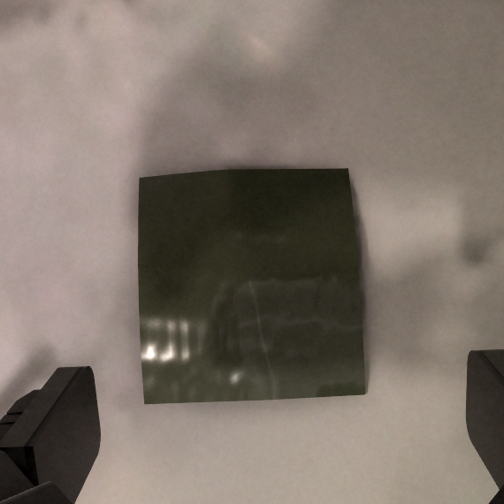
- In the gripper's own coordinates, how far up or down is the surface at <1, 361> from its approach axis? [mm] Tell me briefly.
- It's 14 millimetres down in the gripper's frame.
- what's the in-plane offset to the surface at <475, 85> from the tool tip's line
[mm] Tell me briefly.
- Go 65 millimetres to the right and 71 millimetres up.
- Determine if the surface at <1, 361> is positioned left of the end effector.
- yes
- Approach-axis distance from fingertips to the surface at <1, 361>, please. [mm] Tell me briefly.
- Roughly 44 millimetres.
